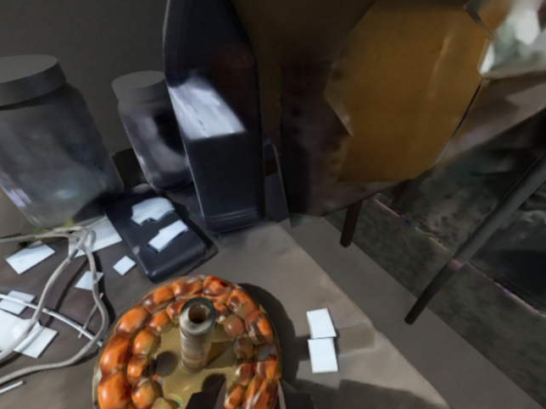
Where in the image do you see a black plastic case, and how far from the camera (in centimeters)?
(116, 212), 32.5 centimeters

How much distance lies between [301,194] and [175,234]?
175mm

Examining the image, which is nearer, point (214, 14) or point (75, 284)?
point (214, 14)

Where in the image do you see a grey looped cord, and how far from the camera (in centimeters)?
(82, 353), 21.2 centimeters

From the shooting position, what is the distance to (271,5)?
0.224 m

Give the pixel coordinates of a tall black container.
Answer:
(225, 107)

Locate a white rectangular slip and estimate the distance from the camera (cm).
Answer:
(26, 259), 29.5 cm

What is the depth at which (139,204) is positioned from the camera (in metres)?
0.334

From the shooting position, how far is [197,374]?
0.185 m

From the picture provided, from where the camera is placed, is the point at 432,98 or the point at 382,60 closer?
the point at 382,60

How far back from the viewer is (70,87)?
0.947ft

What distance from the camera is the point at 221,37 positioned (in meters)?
0.202

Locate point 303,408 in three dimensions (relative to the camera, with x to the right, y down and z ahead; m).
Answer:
(0.013, 0.089, 0.117)

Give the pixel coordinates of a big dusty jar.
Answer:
(81, 176)

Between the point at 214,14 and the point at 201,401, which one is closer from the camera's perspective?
the point at 201,401

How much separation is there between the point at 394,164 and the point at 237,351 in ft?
1.221

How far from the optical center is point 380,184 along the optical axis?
19.32 inches

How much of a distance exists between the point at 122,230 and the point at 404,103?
38.0cm

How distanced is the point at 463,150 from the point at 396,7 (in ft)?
1.455

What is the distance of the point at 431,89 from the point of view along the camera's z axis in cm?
38.6

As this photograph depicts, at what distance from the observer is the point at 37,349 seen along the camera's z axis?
0.222 meters

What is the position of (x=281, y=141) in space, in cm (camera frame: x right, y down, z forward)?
(0.9, -6.8, 30.8)
